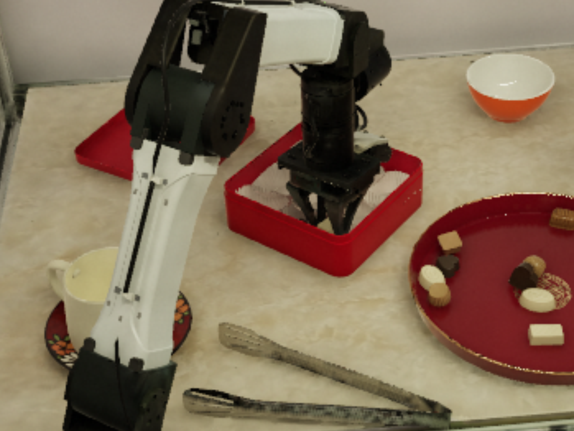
- viewer distance to the red box at (240, 208): 1.32 meters
- camera-to-pixel (337, 216) distance: 1.24 meters
- lens-to-pixel (12, 384) distance: 1.17 meters
- pixel (89, 40) depth estimate: 1.66 meters
- pixel (64, 319) z-depth: 1.23 meters
- lens-to-pixel (96, 53) distance: 1.67 meters
- depth reading for pixel (385, 125): 1.52 meters
